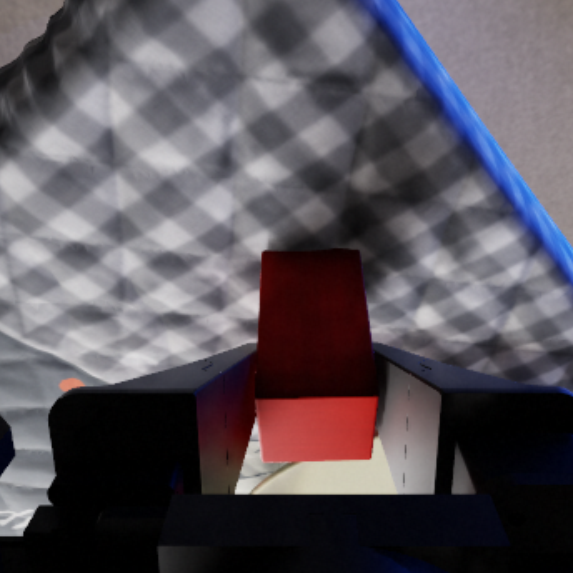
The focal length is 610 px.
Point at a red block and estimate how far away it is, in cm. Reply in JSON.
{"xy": [297, 385], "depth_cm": 15.8}
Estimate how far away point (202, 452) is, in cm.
12.3
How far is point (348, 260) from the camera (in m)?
0.194
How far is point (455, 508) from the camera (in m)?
0.090
